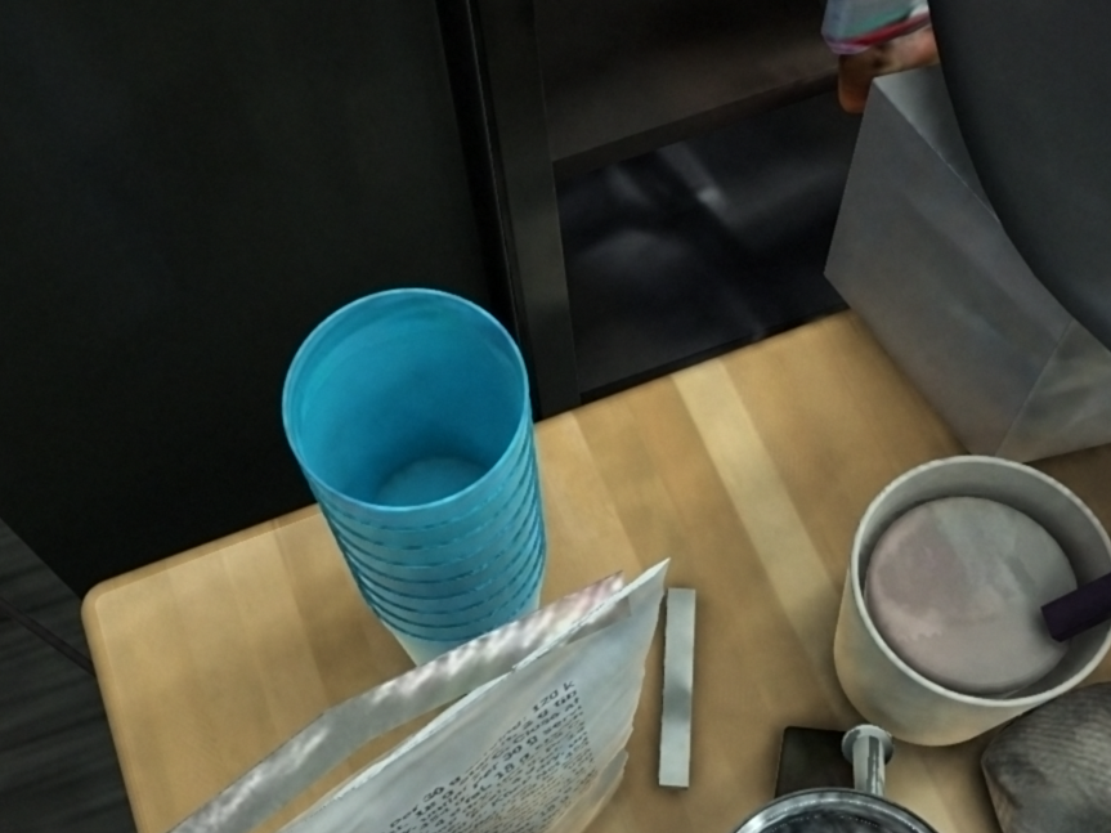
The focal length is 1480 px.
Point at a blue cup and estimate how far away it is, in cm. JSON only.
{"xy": [410, 452], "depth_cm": 56.7}
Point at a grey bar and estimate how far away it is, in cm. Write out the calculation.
Pixel: (675, 710)
Edge pixels: (673, 788), (682, 588)
Size in the image = √((682 - 673)² + (788 - 588)²) = 200 px
Real size ≈ 9.2 cm
Depth = focal length × real size / size in the image = 1480 × 9.2 / 200 = 68.1 cm
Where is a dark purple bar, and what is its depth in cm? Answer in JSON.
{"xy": [1080, 618], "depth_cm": 55.1}
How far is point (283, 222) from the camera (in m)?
0.936
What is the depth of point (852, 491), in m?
0.705
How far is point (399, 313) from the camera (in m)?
0.488
